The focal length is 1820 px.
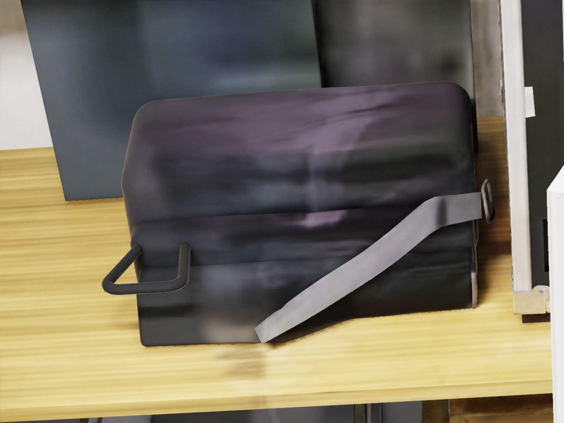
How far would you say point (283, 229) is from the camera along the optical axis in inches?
92.33

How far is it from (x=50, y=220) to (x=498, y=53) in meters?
0.697

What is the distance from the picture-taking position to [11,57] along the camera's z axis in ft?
8.899

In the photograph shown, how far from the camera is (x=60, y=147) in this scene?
8.504ft

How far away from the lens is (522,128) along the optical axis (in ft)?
6.963

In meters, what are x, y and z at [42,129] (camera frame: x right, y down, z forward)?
(-0.367, -0.125, 2.787)

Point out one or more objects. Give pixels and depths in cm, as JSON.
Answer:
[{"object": "black holdall", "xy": [225, 228], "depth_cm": 235.8}]

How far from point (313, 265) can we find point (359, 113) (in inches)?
8.60

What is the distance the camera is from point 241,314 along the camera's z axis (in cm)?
233.5

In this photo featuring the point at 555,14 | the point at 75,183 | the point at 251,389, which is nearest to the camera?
the point at 555,14

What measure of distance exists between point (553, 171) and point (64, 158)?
0.775m

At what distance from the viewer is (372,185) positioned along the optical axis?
2.336 meters

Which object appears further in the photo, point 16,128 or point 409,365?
point 16,128

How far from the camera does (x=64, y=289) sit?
2.483 meters

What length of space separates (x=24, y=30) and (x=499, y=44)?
2.290 feet

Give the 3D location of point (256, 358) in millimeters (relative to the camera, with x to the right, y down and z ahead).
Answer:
(-32, 187, 2319)

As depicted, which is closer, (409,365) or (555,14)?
(555,14)

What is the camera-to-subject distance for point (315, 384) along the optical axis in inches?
89.19
